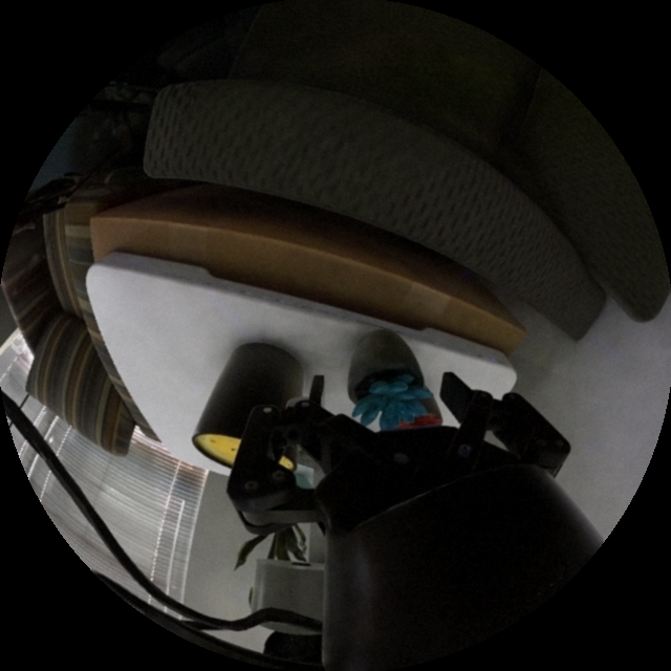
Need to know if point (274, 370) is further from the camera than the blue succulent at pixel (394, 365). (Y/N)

Y

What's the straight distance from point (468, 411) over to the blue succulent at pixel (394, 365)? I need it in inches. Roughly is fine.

about 3 in

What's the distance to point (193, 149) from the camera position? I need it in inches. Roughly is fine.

about 6 in

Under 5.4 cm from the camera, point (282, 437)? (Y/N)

N

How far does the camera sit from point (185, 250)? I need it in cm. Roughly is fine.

about 19 cm

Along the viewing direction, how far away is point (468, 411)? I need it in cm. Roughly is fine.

about 9 cm

